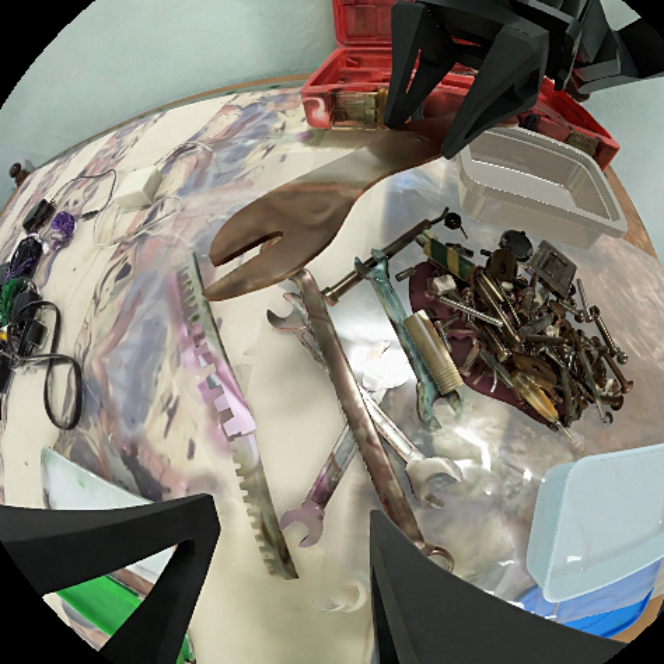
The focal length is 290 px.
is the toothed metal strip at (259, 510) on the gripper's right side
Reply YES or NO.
NO.
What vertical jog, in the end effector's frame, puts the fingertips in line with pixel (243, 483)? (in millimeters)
down by 58
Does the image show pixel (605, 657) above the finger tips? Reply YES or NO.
NO.
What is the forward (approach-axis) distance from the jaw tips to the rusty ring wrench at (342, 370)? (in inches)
4.6
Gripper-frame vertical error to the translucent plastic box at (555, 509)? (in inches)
down by 2.4
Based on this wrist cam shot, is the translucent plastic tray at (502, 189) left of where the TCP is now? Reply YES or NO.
NO.
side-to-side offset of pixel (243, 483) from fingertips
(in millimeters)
left by 60
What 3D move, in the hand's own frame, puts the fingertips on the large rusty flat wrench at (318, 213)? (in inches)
right by 0.1, up by 3.8 and forward by 1.7
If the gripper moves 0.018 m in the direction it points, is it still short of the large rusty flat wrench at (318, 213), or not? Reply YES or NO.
YES.
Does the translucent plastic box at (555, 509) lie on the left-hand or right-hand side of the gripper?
right
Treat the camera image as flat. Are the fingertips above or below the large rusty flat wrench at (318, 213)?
Below.
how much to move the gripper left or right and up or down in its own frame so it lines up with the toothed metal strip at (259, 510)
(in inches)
left by 1.9 and down by 2.9
